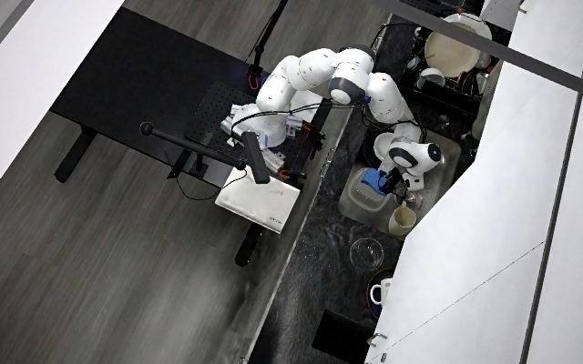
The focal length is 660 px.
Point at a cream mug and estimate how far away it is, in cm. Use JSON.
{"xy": [401, 225], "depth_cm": 268.4}
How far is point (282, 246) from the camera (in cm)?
333.4
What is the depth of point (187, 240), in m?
3.263
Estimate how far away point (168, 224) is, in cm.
328.4
